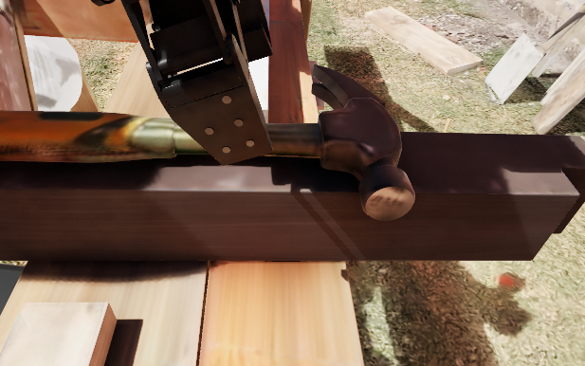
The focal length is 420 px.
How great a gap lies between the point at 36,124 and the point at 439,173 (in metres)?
0.24

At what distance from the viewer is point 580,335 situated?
3.347 ft

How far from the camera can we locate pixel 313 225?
0.27 meters

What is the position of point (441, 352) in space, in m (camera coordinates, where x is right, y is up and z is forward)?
(0.345, -0.393, 0.968)

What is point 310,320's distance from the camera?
0.27m

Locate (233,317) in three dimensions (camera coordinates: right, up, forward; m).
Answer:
(-0.037, -0.084, 0.263)

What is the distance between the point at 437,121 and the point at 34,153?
1.61 meters

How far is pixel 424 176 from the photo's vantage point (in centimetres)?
26.5

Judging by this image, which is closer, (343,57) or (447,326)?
(447,326)

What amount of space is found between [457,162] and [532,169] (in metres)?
0.05

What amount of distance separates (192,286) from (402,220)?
0.14 meters

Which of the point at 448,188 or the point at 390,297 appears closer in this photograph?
the point at 448,188

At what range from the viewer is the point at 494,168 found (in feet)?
0.90

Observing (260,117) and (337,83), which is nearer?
(260,117)

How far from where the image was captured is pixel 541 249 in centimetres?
121.2

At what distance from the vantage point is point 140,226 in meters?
0.26

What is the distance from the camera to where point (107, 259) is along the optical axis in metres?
0.29
